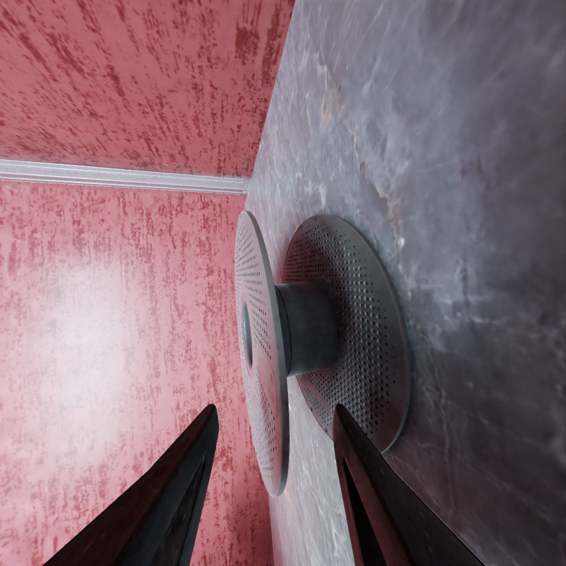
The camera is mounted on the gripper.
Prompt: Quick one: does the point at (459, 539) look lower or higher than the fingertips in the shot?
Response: Lower

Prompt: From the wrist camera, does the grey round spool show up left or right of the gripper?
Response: Right

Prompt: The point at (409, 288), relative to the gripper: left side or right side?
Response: Right

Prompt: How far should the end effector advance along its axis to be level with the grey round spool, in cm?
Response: Approx. 6.0cm

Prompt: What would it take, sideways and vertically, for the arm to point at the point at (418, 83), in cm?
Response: Right by 6.1cm and up by 14.3cm

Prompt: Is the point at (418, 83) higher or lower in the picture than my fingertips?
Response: Higher

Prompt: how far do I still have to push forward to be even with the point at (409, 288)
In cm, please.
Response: Approx. 2.0cm

